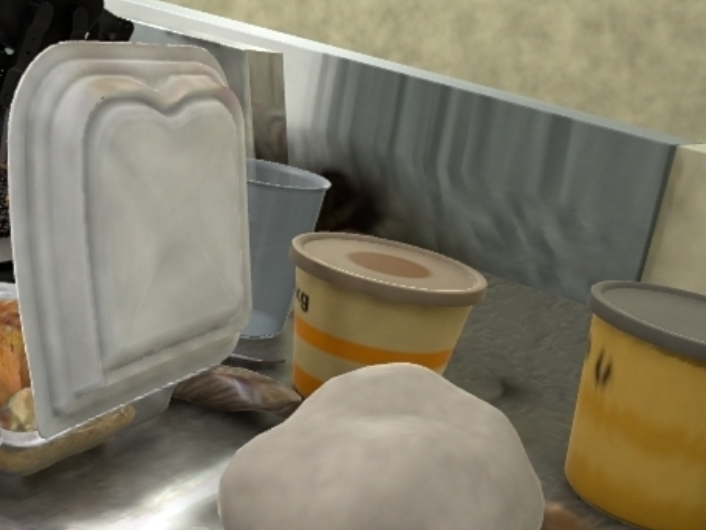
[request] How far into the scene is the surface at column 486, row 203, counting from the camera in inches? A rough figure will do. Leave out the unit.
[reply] 52
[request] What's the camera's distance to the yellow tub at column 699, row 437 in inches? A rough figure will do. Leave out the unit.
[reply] 27
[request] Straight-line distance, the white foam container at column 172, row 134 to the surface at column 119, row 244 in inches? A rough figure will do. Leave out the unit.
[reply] 3
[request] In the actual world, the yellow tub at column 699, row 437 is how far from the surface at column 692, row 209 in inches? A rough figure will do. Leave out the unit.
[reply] 23
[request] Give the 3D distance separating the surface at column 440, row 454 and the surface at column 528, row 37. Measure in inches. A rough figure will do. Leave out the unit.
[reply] 70
